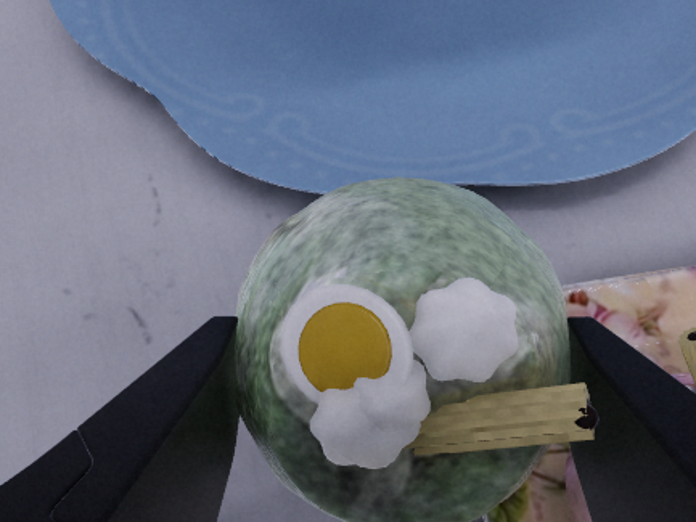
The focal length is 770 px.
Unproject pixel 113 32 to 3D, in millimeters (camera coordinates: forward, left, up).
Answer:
(249, 74, 72)

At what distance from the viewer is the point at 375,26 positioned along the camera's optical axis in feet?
0.846

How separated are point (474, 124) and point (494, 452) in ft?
0.496

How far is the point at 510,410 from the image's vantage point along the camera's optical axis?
9.1 cm

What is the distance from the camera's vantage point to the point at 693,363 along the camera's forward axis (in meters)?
0.149

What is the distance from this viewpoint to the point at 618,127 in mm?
216

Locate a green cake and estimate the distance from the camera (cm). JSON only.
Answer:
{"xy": [413, 323], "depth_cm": 9.3}

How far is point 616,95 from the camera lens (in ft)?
0.746

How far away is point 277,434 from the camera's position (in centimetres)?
9.9

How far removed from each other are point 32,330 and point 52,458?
156mm

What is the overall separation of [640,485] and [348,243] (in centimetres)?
4.7

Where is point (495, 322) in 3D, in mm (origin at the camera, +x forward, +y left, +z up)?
(86, -17, -7)

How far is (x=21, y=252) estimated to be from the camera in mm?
238

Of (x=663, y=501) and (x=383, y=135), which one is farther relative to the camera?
(x=383, y=135)

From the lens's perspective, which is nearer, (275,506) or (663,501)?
(663,501)

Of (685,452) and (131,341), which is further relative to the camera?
(131,341)

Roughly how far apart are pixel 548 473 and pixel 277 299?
0.115m

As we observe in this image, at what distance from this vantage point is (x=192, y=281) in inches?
8.97
